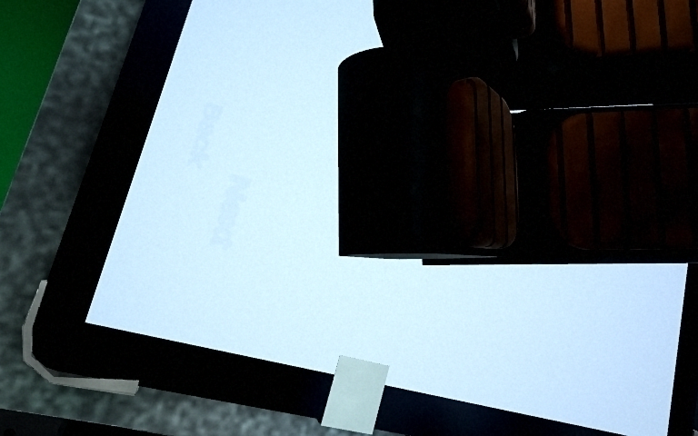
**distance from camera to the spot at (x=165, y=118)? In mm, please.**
Approximately 151 millimetres

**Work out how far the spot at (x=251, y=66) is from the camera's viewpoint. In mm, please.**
Approximately 160 millimetres

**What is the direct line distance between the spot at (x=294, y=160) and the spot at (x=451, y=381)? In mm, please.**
Approximately 93 millimetres

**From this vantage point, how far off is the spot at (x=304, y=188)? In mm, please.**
Approximately 161 millimetres

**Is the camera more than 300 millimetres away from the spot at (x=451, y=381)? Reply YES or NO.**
NO

